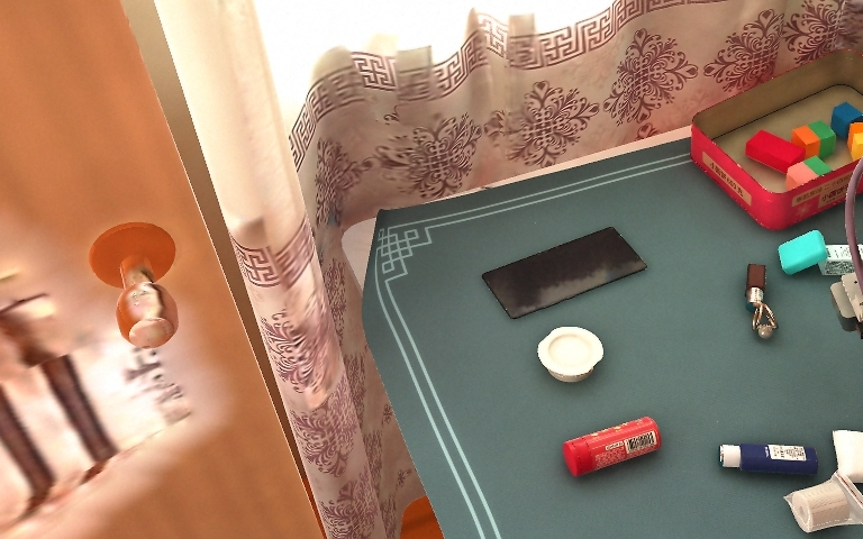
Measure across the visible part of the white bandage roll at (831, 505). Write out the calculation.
Actual size ≈ 6.2 cm
Edge pixels: (797, 523), (859, 491)
Apparent size = √((859 - 797)² + (523 - 491)²) = 70 px
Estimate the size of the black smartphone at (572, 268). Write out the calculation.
Actual size ≈ 17.7 cm
Edge pixels: (495, 297), (631, 247)
Apparent size = √((631 - 495)² + (297 - 247)²) = 145 px
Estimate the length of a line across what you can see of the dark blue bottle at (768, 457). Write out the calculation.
Actual size ≈ 7.1 cm
Edge pixels: (740, 456), (818, 461)
Apparent size = √((818 - 740)² + (461 - 456)²) = 78 px
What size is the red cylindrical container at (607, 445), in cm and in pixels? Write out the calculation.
Actual size ≈ 7.1 cm
Edge pixels: (591, 452), (658, 430)
Apparent size = √((658 - 591)² + (452 - 430)²) = 71 px
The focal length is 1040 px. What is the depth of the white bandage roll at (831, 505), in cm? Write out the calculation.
Distance = focal length · actual size / apparent size = 1040 · 6.2 / 70 = 92.1 cm
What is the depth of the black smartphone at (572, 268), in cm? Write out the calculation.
Distance = focal length · actual size / apparent size = 1040 · 17.7 / 145 = 127.0 cm
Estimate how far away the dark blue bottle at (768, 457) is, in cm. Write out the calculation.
Distance = focal length · actual size / apparent size = 1040 · 7.1 / 78 = 94.7 cm
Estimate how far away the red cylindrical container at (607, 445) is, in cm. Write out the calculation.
Distance = focal length · actual size / apparent size = 1040 · 7.1 / 71 = 104.0 cm
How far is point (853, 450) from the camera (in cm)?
98.6
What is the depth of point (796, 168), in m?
1.252
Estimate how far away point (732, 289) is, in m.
1.177
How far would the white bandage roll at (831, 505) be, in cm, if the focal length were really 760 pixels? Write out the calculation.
Distance = focal length · actual size / apparent size = 760 · 6.2 / 70 = 67.3 cm
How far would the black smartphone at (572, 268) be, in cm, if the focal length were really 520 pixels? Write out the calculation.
Distance = focal length · actual size / apparent size = 520 · 17.7 / 145 = 63.5 cm
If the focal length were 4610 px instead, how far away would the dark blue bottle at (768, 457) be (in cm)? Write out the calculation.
Distance = focal length · actual size / apparent size = 4610 · 7.1 / 78 = 419.6 cm
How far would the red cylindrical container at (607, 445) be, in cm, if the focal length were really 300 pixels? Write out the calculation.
Distance = focal length · actual size / apparent size = 300 · 7.1 / 71 = 30.0 cm
